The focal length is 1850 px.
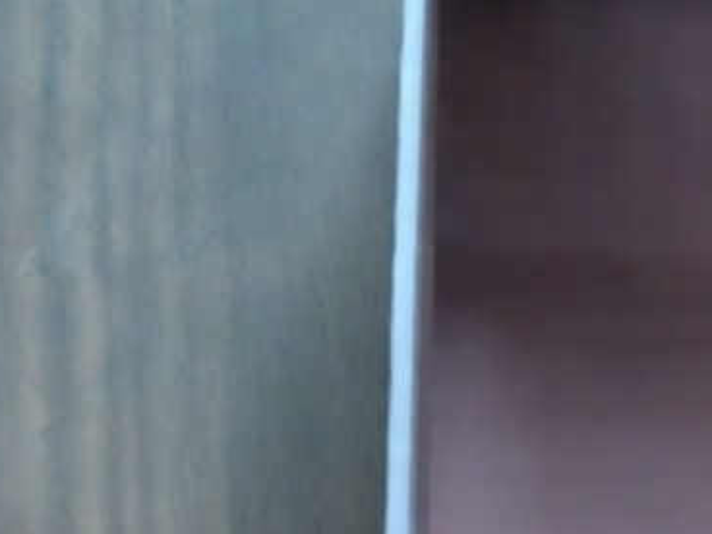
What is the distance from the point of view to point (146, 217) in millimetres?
238

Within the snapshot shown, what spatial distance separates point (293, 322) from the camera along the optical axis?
0.23 metres

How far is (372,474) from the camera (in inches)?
9.03

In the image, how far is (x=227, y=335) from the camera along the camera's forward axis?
23.4 cm

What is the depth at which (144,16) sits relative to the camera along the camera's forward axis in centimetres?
24.5

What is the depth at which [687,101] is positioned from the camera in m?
0.24

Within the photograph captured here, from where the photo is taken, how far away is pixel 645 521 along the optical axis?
0.736ft

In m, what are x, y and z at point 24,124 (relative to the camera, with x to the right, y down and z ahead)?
(-0.044, -0.019, 0.242)

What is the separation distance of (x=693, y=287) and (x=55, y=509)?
84 millimetres

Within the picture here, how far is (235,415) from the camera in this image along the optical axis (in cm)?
23.2

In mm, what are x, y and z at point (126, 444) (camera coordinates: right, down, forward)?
(-29, 22, 231)

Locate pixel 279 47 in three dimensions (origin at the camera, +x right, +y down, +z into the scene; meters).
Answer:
(-0.010, -0.029, 0.243)

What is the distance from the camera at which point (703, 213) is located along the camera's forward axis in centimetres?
23.3
